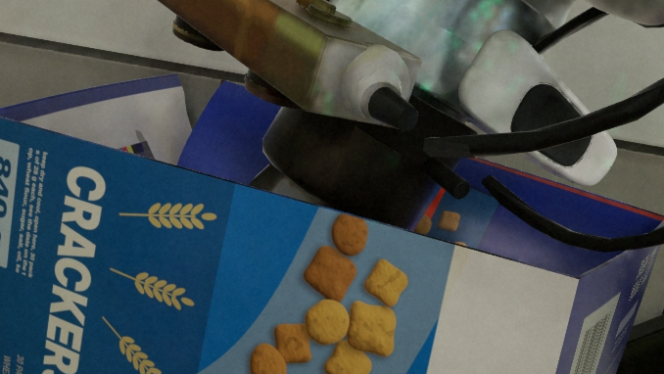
- What's the distance to the point at (232, 2) from the camera position? Tell me briefly.
- That's 297 millimetres.
- Which is more close to camera, the point at (465, 247) or the point at (417, 97)? Tell me briefly.
- The closer one is the point at (465, 247).
- Estimate how far the point at (232, 2) lies from the point at (93, 128) in the physical scene. Tell me briefly.
- Looks like 141 millimetres.
- Is the point at (581, 217) farther from the camera than the point at (120, 272), or is it the other way around? Tell me briefly.
- My answer is the point at (581, 217).
- What's the camera's distance to the point at (93, 128)? Tell me briefly.
- It's about 411 millimetres away.
- Can you estimate how far the point at (294, 239) is from the point at (581, 217)? Tell me briefly.
- It's about 170 millimetres.
- How far does the point at (417, 97) sit from the point at (120, 272)? Tell me briefly.
- I'd say 130 millimetres.
